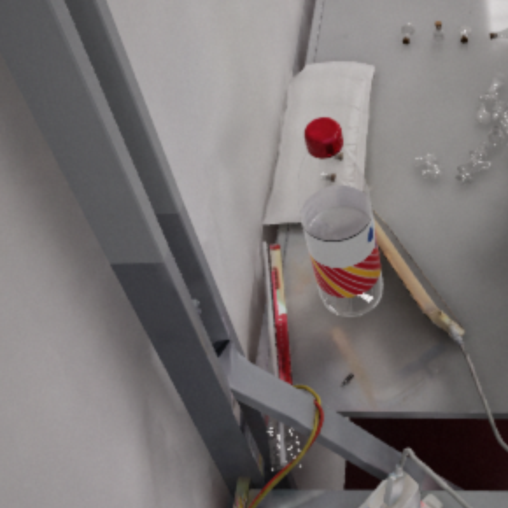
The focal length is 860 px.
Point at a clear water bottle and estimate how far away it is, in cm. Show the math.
Pixel: (333, 253)
Edges: (304, 236), (374, 222)
Size in pixels = √((374 - 304)² + (236 - 222)²) = 71 px
Physical size ≈ 6.3 cm
Depth = focal length × physical size / size in pixels = 860 × 6.3 / 71 = 76.3 cm
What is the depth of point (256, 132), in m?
0.919
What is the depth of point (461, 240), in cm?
89.5
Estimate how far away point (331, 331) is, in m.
0.833
